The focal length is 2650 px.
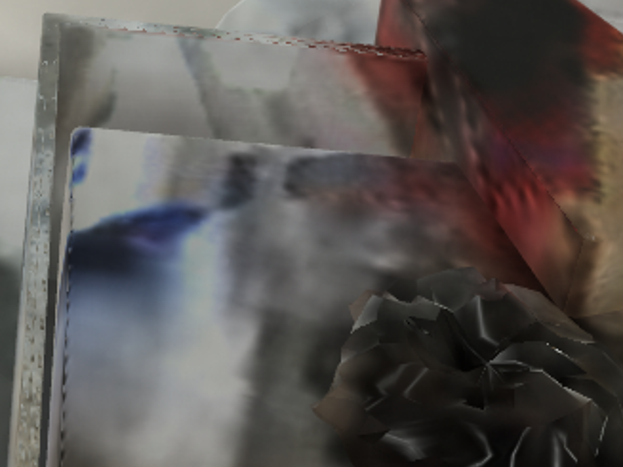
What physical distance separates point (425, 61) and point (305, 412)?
4.11 inches

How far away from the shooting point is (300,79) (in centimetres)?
57.7

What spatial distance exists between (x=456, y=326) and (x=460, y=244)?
42 mm

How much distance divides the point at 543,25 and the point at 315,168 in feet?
0.202

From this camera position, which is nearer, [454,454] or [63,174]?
[454,454]

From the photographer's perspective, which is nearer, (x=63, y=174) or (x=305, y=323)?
(x=305, y=323)

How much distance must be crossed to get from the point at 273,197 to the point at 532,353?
0.073 meters

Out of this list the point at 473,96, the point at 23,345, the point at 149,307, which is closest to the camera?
the point at 23,345

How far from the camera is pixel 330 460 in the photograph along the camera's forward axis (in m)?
0.496

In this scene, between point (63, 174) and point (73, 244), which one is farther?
point (63, 174)

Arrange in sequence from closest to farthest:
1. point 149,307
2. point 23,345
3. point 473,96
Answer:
point 23,345 → point 149,307 → point 473,96

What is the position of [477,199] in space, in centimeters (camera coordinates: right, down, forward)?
(3.5, -0.7, 56.4)

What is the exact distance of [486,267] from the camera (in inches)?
21.52

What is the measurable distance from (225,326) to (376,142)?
0.086 m

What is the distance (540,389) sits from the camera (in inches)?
19.67

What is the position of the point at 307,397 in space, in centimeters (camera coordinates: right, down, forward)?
(-0.1, 3.1, 50.8)

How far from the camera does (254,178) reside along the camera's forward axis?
0.557 metres

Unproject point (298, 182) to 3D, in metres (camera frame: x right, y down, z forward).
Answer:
(-0.003, -0.011, 0.558)

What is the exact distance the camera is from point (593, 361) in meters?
0.516

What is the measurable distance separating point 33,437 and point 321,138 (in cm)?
14.5

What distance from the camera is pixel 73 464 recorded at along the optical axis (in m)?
0.482

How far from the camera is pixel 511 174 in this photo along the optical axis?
0.549 metres

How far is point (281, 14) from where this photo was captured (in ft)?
2.196
